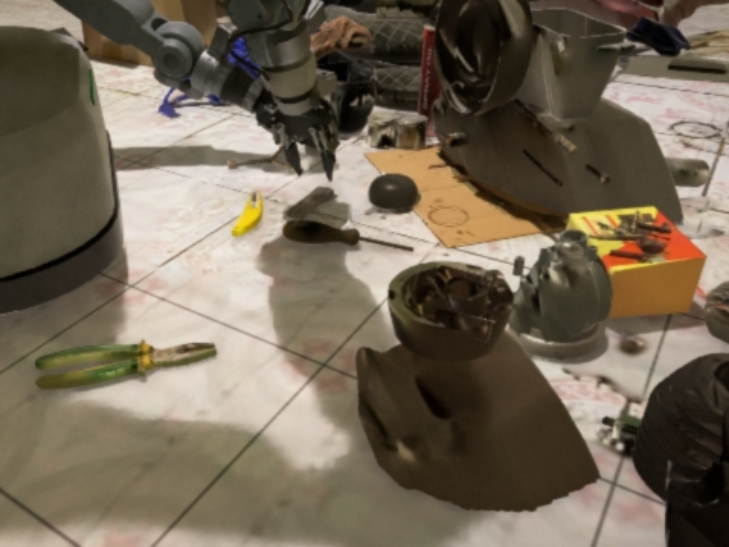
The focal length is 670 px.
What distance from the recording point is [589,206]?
3.217 ft

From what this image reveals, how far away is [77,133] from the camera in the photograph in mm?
744

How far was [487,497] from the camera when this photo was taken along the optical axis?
0.563m

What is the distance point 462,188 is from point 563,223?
0.180 metres

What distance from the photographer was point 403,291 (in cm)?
59.9

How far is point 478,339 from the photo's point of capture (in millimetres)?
544

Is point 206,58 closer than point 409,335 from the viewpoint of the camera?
No

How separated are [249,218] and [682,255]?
1.894ft

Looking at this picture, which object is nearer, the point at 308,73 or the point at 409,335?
the point at 409,335

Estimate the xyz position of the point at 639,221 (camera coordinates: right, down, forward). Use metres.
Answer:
(0.337, -0.063, 0.851)

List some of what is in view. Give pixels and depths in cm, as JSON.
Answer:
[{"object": "dark grey block", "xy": [299, 212], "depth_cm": 102.0}, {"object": "brown cardboard sheet", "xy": [447, 204], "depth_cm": 105.8}]

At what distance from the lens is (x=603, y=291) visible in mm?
729

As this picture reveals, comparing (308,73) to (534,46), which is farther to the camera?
(534,46)

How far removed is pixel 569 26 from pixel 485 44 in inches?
4.74

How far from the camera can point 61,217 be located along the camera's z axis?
0.734 meters

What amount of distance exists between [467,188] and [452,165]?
0.315ft

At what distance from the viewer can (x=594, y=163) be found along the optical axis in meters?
0.963

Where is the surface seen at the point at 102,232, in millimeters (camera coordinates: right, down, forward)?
(-323, -51, 804)
